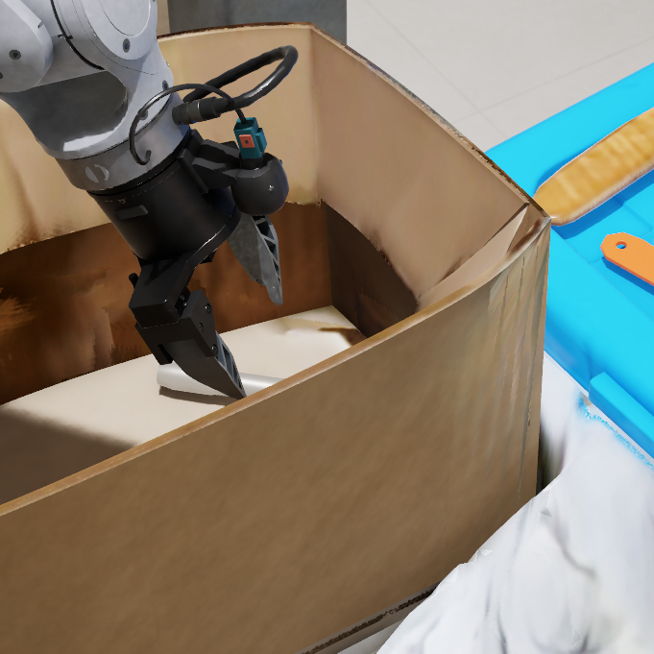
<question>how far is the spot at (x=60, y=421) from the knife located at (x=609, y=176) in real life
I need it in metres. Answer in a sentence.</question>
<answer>The knife located at (x=609, y=176) and the spot at (x=60, y=421) are 0.43 m apart.</answer>
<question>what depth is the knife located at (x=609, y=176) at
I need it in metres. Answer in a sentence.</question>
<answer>From the viewpoint of this photo, the knife located at (x=609, y=176) is 1.43 m away.</answer>
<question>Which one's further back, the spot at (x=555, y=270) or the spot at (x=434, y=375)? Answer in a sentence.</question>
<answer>As for the spot at (x=555, y=270) and the spot at (x=434, y=375), the farther away is the spot at (x=555, y=270).</answer>
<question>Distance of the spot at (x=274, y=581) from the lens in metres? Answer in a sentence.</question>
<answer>Relative to the camera, the spot at (x=274, y=581) sits at a depth of 1.24 m.</answer>
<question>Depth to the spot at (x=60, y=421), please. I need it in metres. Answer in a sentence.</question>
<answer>In camera coordinates, the spot at (x=60, y=421) has a depth of 1.47 m.</answer>
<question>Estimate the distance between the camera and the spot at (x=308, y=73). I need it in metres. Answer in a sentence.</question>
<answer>From the lens, the spot at (x=308, y=73) is about 1.39 m away.</answer>
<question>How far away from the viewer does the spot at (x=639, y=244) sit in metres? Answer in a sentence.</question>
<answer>The camera is separated from the spot at (x=639, y=244) by 1.40 m.</answer>
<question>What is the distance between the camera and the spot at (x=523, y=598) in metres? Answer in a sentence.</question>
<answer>The spot at (x=523, y=598) sits 1.32 m from the camera.</answer>
